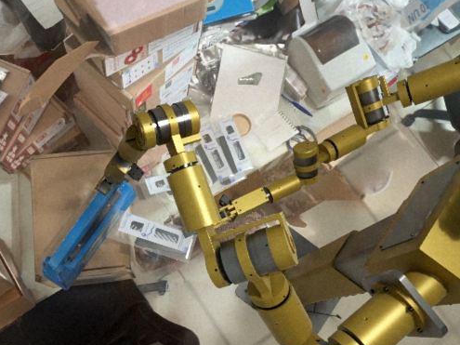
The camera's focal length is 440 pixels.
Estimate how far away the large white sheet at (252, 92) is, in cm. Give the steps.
Physical size ≈ 22.7 cm
Endpoints: (216, 85), (279, 97)
Size in the image = √((279 − 216)² + (97 − 85)²) = 64 px
Distance = focal length × physical size / size in the image = 440 × 22.7 / 64 = 156.1 cm
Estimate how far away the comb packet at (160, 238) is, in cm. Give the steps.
Physical size ≈ 22.1 cm
Endpoints: (110, 222), (193, 249)
Size in the image = √((193 − 110)² + (249 − 222)²) = 87 px
Distance = focal length × physical size / size in the image = 440 × 22.1 / 87 = 111.8 cm
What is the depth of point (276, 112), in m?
1.545
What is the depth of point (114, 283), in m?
1.628
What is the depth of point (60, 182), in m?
1.272
